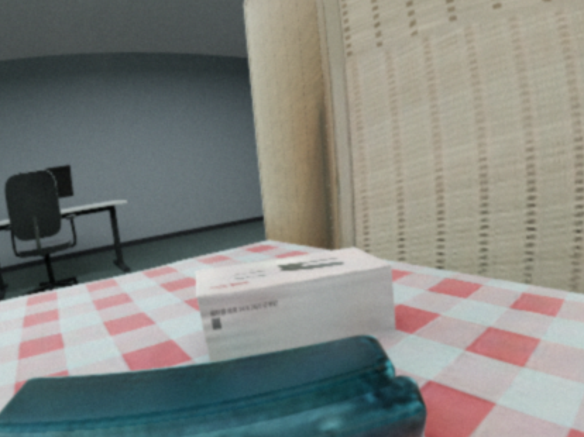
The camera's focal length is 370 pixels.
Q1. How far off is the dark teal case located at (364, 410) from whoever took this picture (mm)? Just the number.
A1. 117

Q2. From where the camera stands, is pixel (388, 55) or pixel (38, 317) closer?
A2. pixel (38, 317)

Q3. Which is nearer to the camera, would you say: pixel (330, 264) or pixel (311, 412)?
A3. pixel (311, 412)

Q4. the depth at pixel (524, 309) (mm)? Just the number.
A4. 236

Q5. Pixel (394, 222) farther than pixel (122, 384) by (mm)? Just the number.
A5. 444

